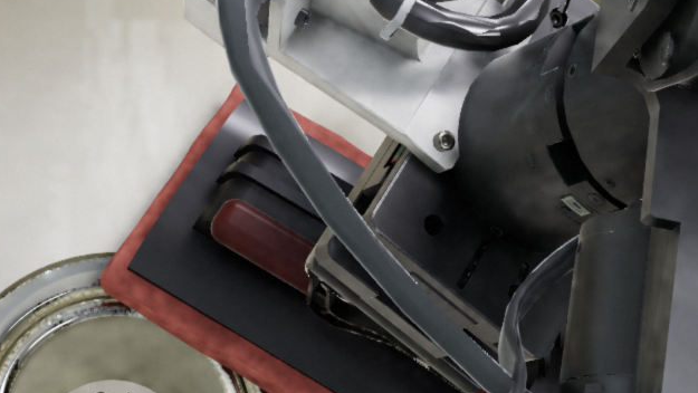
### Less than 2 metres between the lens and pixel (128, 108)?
Yes.

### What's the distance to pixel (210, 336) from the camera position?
0.607 metres.

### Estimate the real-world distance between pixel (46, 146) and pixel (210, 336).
0.095 metres.

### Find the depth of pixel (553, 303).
0.504 metres.

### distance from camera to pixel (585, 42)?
0.447 metres.

